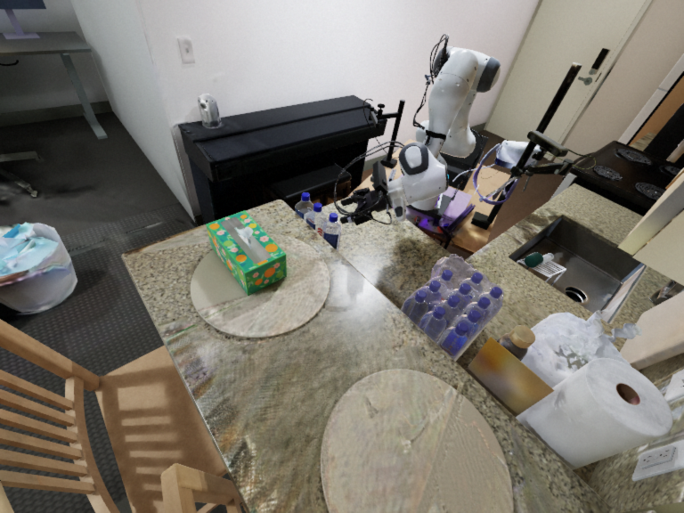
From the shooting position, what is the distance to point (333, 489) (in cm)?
57.3

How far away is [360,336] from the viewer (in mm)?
810

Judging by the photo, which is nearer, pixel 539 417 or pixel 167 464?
pixel 539 417

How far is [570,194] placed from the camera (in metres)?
1.705

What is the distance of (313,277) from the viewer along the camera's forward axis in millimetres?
922

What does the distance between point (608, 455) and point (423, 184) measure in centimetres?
73.2

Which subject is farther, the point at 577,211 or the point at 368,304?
the point at 577,211

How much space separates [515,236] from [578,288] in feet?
1.271

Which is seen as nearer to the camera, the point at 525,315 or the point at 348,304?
the point at 348,304

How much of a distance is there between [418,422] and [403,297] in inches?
17.90

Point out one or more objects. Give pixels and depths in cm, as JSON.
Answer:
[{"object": "green tissue box", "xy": [232, 247], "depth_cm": 84.5}, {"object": "placemat", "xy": [265, 315], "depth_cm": 81.3}]

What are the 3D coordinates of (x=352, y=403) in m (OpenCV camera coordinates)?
(0.022, 0.317, 0.682)

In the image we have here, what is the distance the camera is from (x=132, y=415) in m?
0.932

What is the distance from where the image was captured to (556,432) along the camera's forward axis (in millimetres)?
675

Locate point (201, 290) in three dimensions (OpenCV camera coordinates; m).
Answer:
(-0.373, 0.091, 0.844)

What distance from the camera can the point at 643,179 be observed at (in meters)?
1.801

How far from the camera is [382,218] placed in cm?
136.2

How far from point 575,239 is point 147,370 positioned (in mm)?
1902
